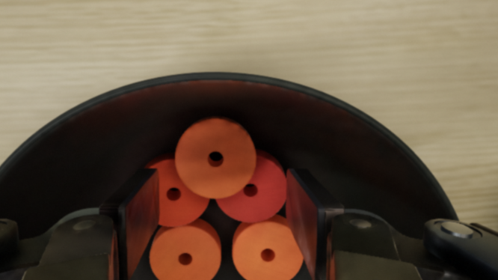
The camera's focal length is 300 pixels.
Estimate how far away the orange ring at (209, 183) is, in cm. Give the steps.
Physical size ≈ 3.7 cm
Edge pixels: (215, 116), (215, 198)
Apparent size = 198 - 116 = 82 px
Depth = focal length · physical size / apparent size = 300 · 3.7 / 82 = 13.5 cm
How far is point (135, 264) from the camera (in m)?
0.09
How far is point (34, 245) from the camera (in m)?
0.07
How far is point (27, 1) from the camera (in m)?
0.14
